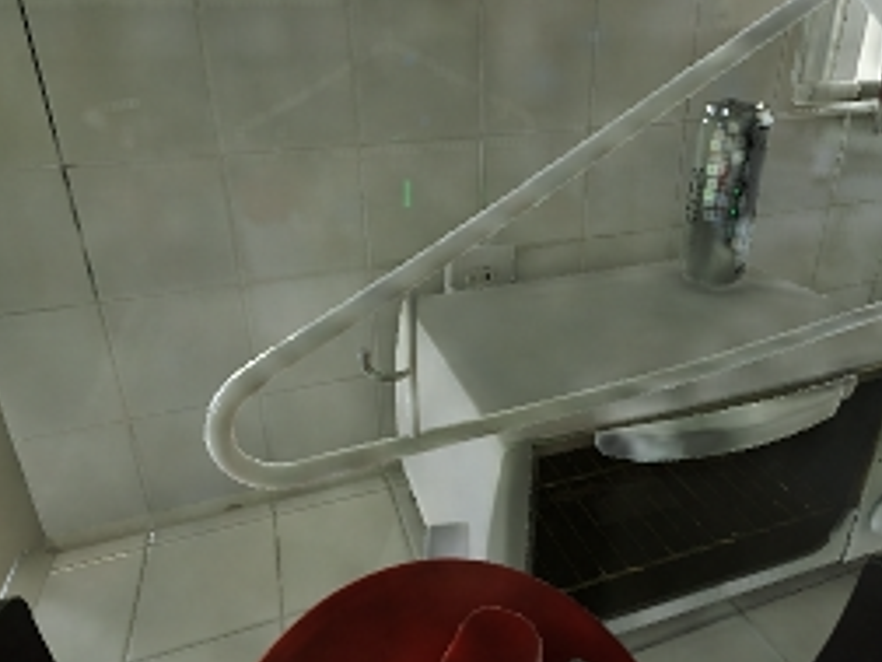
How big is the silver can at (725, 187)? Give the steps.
True size ~ 16.5 cm
Edge pixels: (711, 287), (738, 98)
Size in pixels = sqrt((738 - 711)**2 + (287 - 98)**2) = 191 px
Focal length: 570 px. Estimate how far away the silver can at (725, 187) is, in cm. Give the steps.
Depth = focal length * true size / size in pixels = 570 * 16.5 / 191 = 49.2 cm
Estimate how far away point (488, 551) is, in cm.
32.6
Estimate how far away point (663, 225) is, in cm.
60.8
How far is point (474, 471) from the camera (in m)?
0.342
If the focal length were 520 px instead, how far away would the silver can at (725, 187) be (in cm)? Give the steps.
Depth = focal length * true size / size in pixels = 520 * 16.5 / 191 = 44.9 cm
